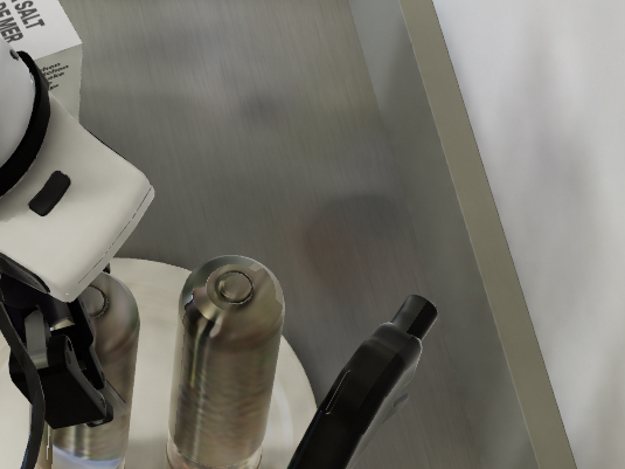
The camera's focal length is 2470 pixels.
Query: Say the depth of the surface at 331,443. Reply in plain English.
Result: About 110 cm from the camera.
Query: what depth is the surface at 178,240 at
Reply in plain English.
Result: The surface at 178,240 sits about 150 cm away.
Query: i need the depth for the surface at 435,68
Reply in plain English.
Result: I'd estimate 146 cm.
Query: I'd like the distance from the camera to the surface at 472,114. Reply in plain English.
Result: 144 cm.
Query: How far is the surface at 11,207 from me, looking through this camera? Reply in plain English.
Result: Depth: 105 cm.
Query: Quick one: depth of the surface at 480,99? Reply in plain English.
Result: The camera is 142 cm from the surface at 480,99.
